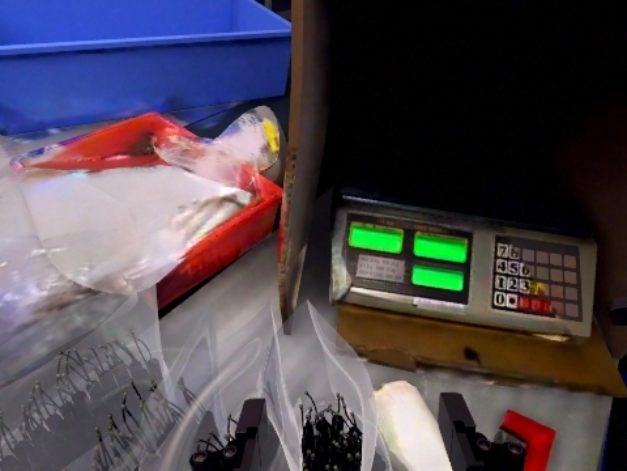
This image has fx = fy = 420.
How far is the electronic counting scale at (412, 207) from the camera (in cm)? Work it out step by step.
Physical size ≈ 34.3 cm
Edges: (330, 209), (596, 249)
Apparent size = sqrt((596 - 330)^2 + (249 - 209)^2) = 269 px
Distance = focal length * physical size / apparent size = 420 * 34.3 / 269 = 53.6 cm
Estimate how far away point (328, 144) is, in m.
0.812
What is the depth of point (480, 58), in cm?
68.7
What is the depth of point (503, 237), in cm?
53.4
